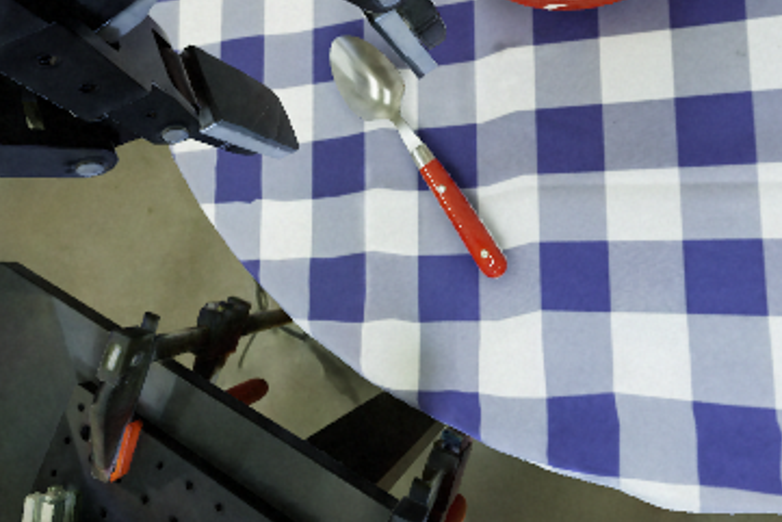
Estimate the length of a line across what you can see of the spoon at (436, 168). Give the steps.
Real span ≈ 17.9 cm
Opposite edges: (335, 41), (500, 247)
Span in pixels = √((500 − 335)² + (247 − 41)²) = 264 px
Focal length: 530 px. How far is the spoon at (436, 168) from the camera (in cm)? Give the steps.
Depth = focal length × real span / span in pixels = 530 × 17.9 / 264 = 35.9 cm
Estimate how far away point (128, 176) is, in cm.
139.3
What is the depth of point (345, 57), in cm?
36.8
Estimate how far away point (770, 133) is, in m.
0.301
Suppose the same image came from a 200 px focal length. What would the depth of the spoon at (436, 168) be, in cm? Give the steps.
Depth = focal length × real span / span in pixels = 200 × 17.9 / 264 = 13.6 cm
